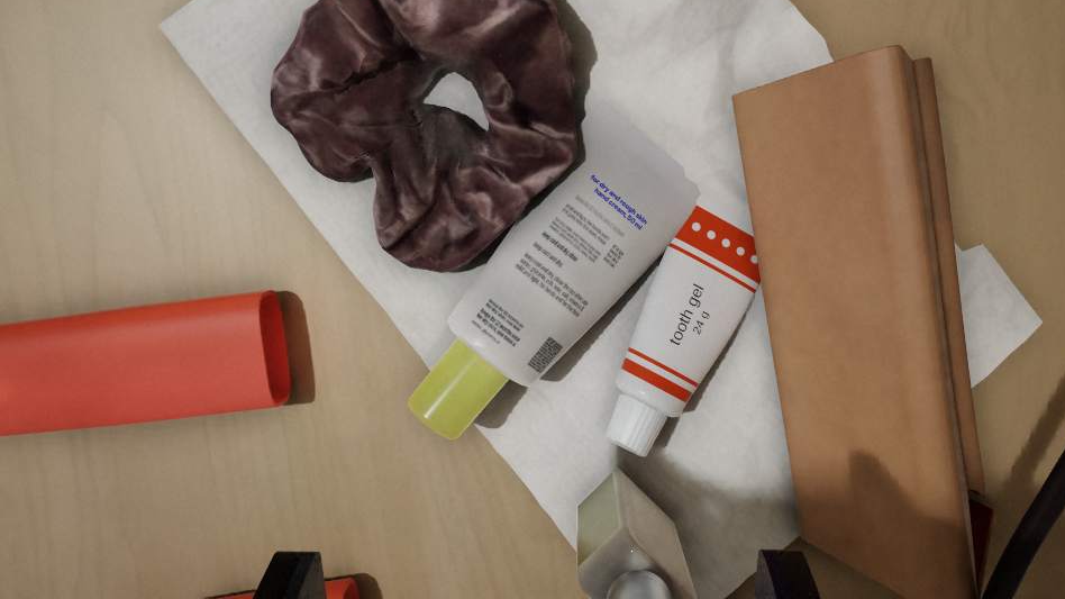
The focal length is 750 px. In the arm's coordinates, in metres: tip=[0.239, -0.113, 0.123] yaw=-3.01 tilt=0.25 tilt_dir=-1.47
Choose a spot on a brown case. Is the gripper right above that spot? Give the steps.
Brown case: at (865, 125)
Where the gripper would land: (556, 383)
Error right in the image: about 0.086 m
Error up in the image: about 0.086 m
Image right, in the arm's axes = (cos(yaw), sin(yaw)) = (cos(-3.01), sin(-3.01)) = (-0.991, -0.131)
Image up, in the arm's axes = (-sin(yaw), cos(yaw)) = (0.131, -0.991)
Move = error right * image right + error up * image up = 0.086 * (-0.991, -0.131) + 0.086 * (0.131, -0.991) = (-0.074, -0.096) m
Target = tip + move = (0.239, -0.113) + (-0.074, -0.096) = (0.165, -0.209) m
Length of the move = sqrt((-0.074)^2 + (-0.096)^2) = 0.121 m
Lined up (within 0.02 m)? 0.121 >= 0.02, so no
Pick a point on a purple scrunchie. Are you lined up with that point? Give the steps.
Purple scrunchie: at (327, 73)
Where the gripper would land: (556, 383)
Error right in the image: about -0.073 m
Error up in the image: about 0.106 m
Image right, in the arm's axes = (cos(yaw), sin(yaw)) = (cos(-3.01), sin(-3.01)) = (-0.991, -0.131)
Image up, in the arm's axes = (-sin(yaw), cos(yaw)) = (0.131, -0.991)
Move = error right * image right + error up * image up = -0.073 * (-0.991, -0.131) + 0.106 * (0.131, -0.991) = (0.086, -0.095) m
Target = tip + move = (0.239, -0.113) + (0.086, -0.095) = (0.325, -0.208) m
Length of the move = sqrt(0.086^2 + (-0.095)^2) = 0.128 m
Lined up (within 0.02 m)? 0.128 >= 0.02, so no
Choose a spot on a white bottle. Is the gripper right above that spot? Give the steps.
White bottle: at (555, 297)
Where the gripper would land: (556, 383)
Error right in the image: about 0.000 m
Error up in the image: about 0.034 m
Image right, in the arm's axes = (cos(yaw), sin(yaw)) = (cos(-3.01), sin(-3.01)) = (-0.991, -0.131)
Image up, in the arm's axes = (-sin(yaw), cos(yaw)) = (0.131, -0.991)
Move = error right * image right + error up * image up = 0.000 * (-0.991, -0.131) + 0.034 * (0.131, -0.991) = (0.004, -0.034) m
Target = tip + move = (0.239, -0.113) + (0.004, -0.034) = (0.243, -0.147) m
Length of the move = sqrt(0.004^2 + (-0.034)^2) = 0.034 m
Lined up (within 0.02 m)? 0.034 >= 0.02, so no
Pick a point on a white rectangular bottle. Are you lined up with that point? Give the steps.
White rectangular bottle: at (607, 525)
Where the gripper would land: (556, 383)
Error right in the image: about 0.017 m
Error up in the image: about -0.034 m
Image right, in the arm's axes = (cos(yaw), sin(yaw)) = (cos(-3.01), sin(-3.01)) = (-0.991, -0.131)
Image up, in the arm's axes = (-sin(yaw), cos(yaw)) = (0.131, -0.991)
Move = error right * image right + error up * image up = 0.017 * (-0.991, -0.131) + (-0.034) * (0.131, -0.991) = (-0.021, 0.031) m
Target = tip + move = (0.239, -0.113) + (-0.021, 0.031) = (0.218, -0.082) m
Length of the move = sqrt((-0.021)^2 + 0.031^2) = 0.037 m
Lined up (within 0.02 m)? 0.037 >= 0.02, so no
